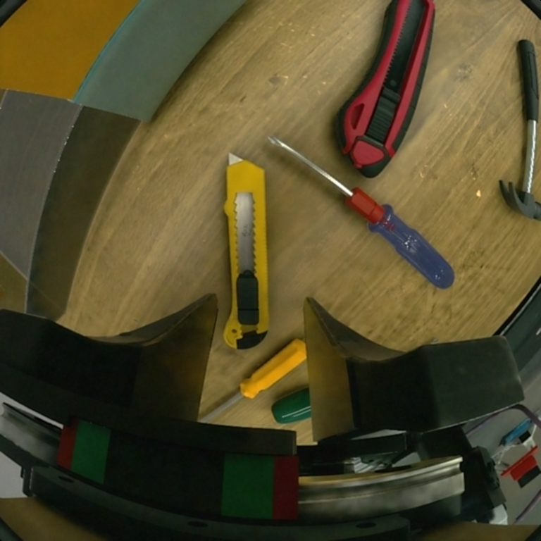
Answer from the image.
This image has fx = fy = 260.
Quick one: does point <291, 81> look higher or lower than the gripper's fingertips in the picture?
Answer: higher
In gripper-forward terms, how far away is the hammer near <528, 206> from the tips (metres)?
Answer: about 0.053 metres
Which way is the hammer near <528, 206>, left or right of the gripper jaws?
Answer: right
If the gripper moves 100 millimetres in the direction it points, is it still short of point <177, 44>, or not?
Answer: no
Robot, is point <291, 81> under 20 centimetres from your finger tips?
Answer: yes
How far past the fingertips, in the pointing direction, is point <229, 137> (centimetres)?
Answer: about 6.8 centimetres
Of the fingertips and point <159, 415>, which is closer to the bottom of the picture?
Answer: point <159, 415>
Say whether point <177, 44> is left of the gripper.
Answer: yes
